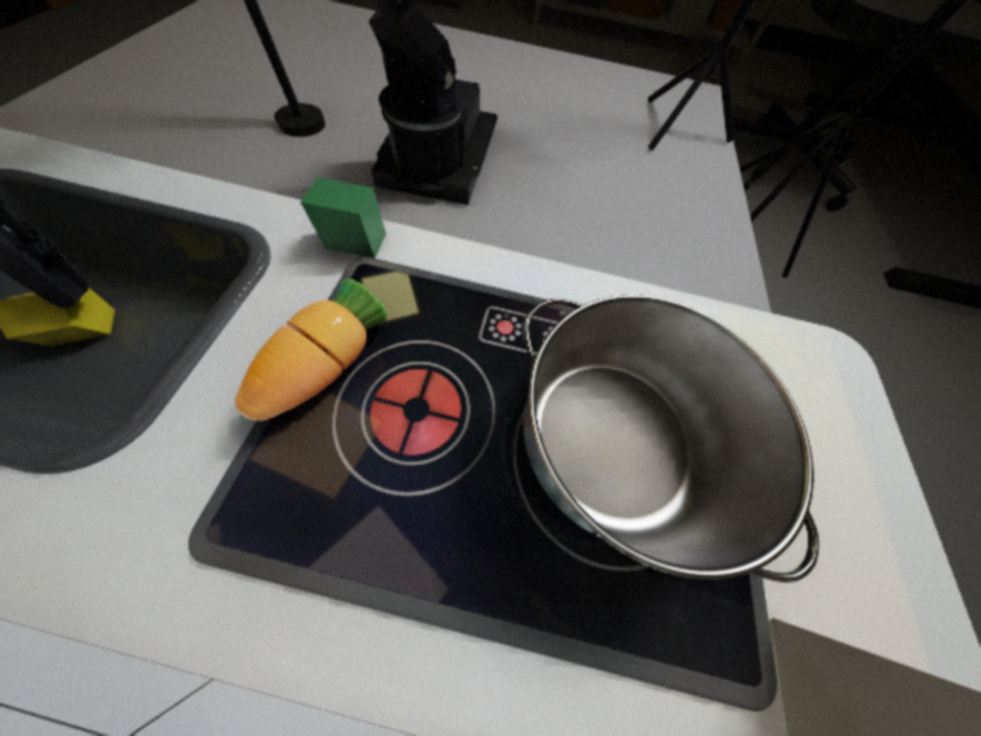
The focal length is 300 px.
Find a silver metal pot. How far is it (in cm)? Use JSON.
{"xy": [666, 399], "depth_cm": 18.6}
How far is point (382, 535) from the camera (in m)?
0.14
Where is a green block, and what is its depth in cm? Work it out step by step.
Pixel: (341, 212)
Endpoints: (336, 251), (350, 184)
Span in the image = √((350 - 336)² + (251 - 184)²) = 68 px
Real span ≈ 4.6 cm
Depth = focal length × real span / span in the image = 300 × 4.6 / 68 = 20.3 cm
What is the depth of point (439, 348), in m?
0.19
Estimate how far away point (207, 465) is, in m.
0.15
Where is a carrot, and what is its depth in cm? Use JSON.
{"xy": [313, 347], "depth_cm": 14.6}
